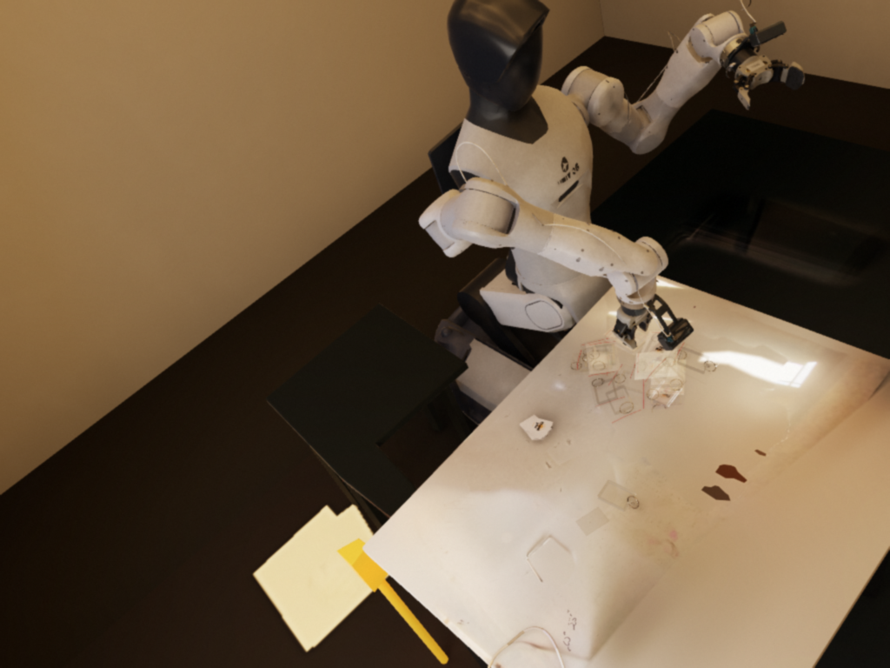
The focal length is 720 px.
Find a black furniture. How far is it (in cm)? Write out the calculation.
Location: (340, 410)
Edges: (322, 463), (452, 354)
Apparent size = sqrt((452 - 322)^2 + (463 - 354)^2) = 170 px
Physical size: about 45.8 cm
Distance = focal length * physical size / apparent size = 720 * 45.8 / 170 = 194.0 cm
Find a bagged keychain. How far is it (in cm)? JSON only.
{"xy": [656, 404], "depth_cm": 150.3}
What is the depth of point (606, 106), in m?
1.699
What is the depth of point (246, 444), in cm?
282.7
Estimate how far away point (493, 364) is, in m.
2.245
